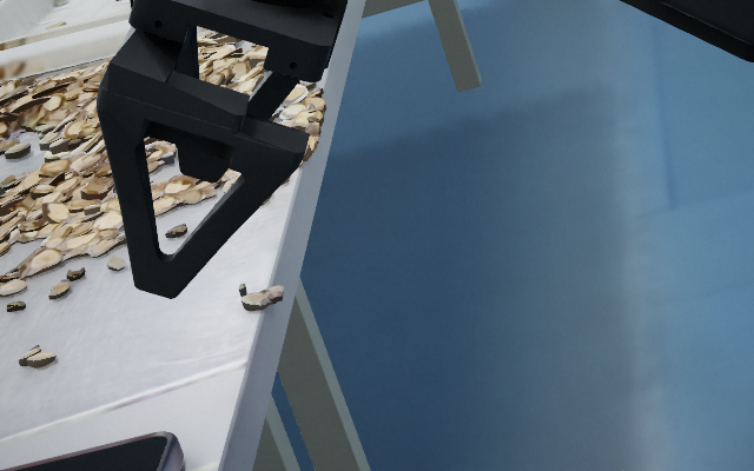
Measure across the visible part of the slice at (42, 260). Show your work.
Physical size ≈ 2.4 cm
Opposite edges: (18, 270), (63, 253)
Size in the image = √((63 − 18)² + (270 − 253)²) = 48 px
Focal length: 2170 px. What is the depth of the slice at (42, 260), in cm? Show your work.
Depth = focal length × physical size ÷ size in the image = 2170 × 2.4 ÷ 48 = 108.5 cm
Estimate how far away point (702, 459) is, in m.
2.24
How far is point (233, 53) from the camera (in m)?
1.32
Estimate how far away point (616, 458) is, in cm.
229.8
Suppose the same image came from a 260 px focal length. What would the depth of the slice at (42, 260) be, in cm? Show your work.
Depth = focal length × physical size ÷ size in the image = 260 × 2.4 ÷ 48 = 13.0 cm
